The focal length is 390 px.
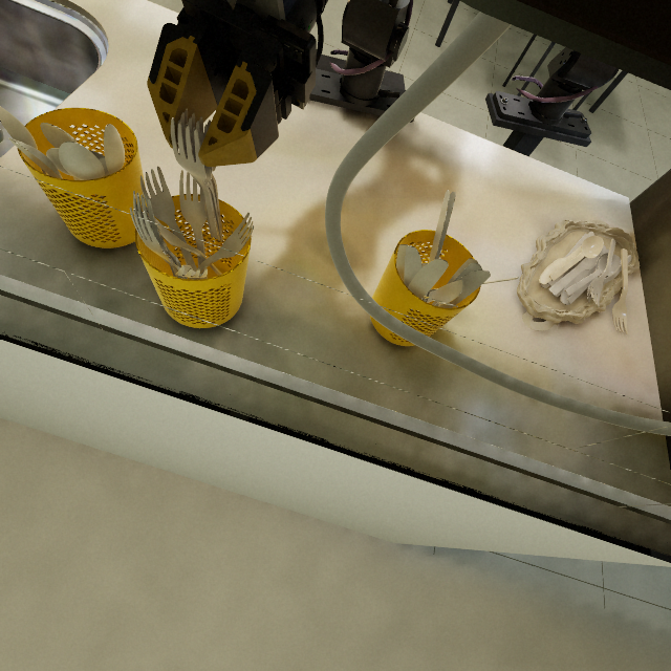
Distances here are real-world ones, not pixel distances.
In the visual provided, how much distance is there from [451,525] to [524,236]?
461mm

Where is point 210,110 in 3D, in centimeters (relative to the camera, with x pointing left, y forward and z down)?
(9.6, 30.0, -17.3)

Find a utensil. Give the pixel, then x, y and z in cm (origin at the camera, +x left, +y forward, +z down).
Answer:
(554, 290), at (-30.5, 54.4, -6.2)

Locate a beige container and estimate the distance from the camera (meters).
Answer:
(539, 261), 0.564 meters

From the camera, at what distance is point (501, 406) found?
1.500ft

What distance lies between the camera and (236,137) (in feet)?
0.855

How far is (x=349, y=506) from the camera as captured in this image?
0.735 metres

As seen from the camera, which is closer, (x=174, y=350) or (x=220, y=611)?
(x=174, y=350)

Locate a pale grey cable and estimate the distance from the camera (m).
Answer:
(466,49), 0.108 m

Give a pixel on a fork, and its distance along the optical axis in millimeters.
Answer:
[189,163], 280 millimeters

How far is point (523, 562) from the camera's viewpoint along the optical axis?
4.138 ft

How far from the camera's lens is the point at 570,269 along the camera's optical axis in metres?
0.579

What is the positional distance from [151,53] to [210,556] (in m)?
1.145

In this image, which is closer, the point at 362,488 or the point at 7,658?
the point at 362,488

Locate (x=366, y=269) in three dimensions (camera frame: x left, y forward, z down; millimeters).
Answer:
(-40, 500, -84)

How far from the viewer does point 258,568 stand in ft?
3.570

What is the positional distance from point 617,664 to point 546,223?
1414mm

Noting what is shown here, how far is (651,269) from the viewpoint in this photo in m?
0.606

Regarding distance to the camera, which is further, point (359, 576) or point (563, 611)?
point (563, 611)

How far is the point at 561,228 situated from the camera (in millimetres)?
610

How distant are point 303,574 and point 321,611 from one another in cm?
10.5
